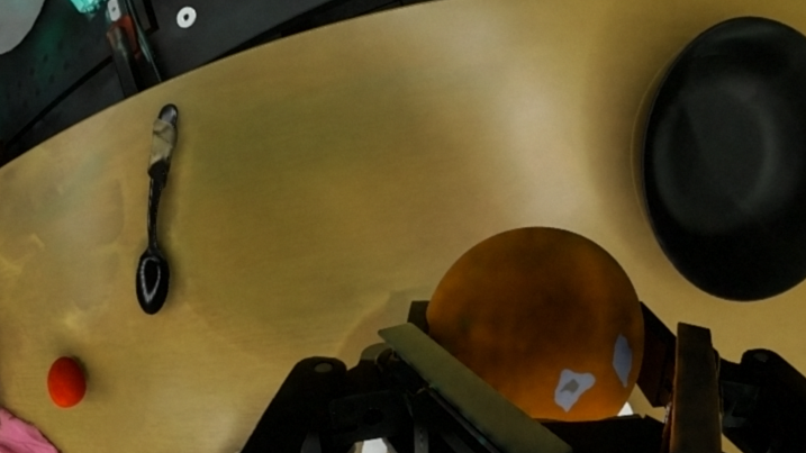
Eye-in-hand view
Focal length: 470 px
Distance, please: fingertips to the black bowl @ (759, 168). Give it in centimetres. Tell me briefly.
About 24.3 cm straight-line.
What's the approach-axis offset to the black spoon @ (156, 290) from the fingertips (centimetres)? Tell me briefly.
The black spoon: 13.6 cm.
I'm teleoperating. How do I nudge the gripper in its own frame to get to the red fruit @ (72, 389) (centimetres)? Reply in plain English.
Estimate: 35.6 cm to the left, 12.6 cm down and 10.9 cm forward.
Camera view: the black spoon left or right of the gripper? Tell me briefly.
Left, as far as I can tell.
